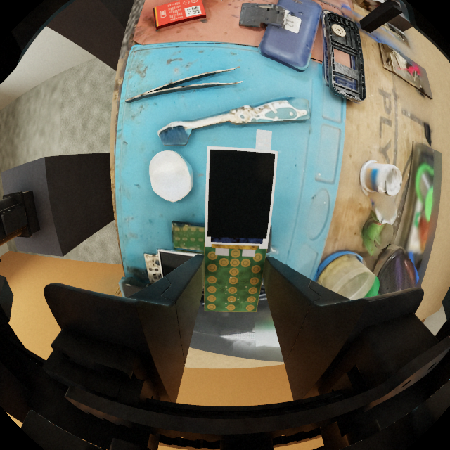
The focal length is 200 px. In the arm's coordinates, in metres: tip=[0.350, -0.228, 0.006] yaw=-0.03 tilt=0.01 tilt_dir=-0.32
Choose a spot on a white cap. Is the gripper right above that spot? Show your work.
White cap: pixel (169, 177)
Going straight down, the gripper lands at: (227, 216)
Offset right in the picture ≈ -0.054 m
Offset up in the picture ≈ 0.038 m
Picture right, in the arm's axes = (cos(yaw), sin(yaw)) = (cos(-0.03), sin(-0.03)) = (1.000, -0.030)
Picture up, in the arm's axes = (-sin(yaw), cos(yaw)) = (0.030, 1.000)
Move = offset right * picture right + offset up * picture up = -0.054 * (1.000, -0.030) + 0.038 * (0.030, 1.000) = (-0.053, 0.040) m
Goal = tip + move = (0.350, -0.228) + (-0.053, 0.040) = (0.297, -0.188) m
Length of the move = sqrt((-0.053)^2 + 0.040^2) = 0.066 m
Lined up (within 0.02 m)? 0.066 >= 0.02, so no
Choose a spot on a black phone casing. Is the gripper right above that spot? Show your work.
Black phone casing: pixel (351, 43)
Going straight down, the gripper lands at: (227, 216)
Offset right in the picture ≈ 0.123 m
Offset up in the picture ≈ 0.208 m
Picture right, in the arm's axes = (cos(yaw), sin(yaw)) = (cos(-0.03), sin(-0.03)) = (1.000, -0.030)
Picture up, in the arm's axes = (-sin(yaw), cos(yaw)) = (0.030, 1.000)
Move = offset right * picture right + offset up * picture up = 0.123 * (1.000, -0.030) + 0.208 * (0.030, 1.000) = (0.129, 0.204) m
Goal = tip + move = (0.350, -0.228) + (0.129, 0.204) = (0.479, -0.024) m
Length of the move = sqrt(0.129^2 + 0.204^2) = 0.241 m
Lined up (within 0.02 m)? 0.241 >= 0.02, so no
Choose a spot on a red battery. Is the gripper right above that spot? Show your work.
Red battery: pixel (184, 8)
Going straight down, the gripper lands at: (227, 216)
Offset right in the picture ≈ -0.056 m
Offset up in the picture ≈ 0.226 m
Picture right, in the arm's axes = (cos(yaw), sin(yaw)) = (cos(-0.03), sin(-0.03)) = (1.000, -0.030)
Picture up, in the arm's axes = (-sin(yaw), cos(yaw)) = (0.030, 1.000)
Move = offset right * picture right + offset up * picture up = -0.056 * (1.000, -0.030) + 0.226 * (0.030, 1.000) = (-0.049, 0.228) m
Goal = tip + move = (0.350, -0.228) + (-0.049, 0.228) = (0.301, 0.000) m
Length of the move = sqrt((-0.049)^2 + 0.228^2) = 0.233 m
Lined up (within 0.02 m)? 0.233 >= 0.02, so no
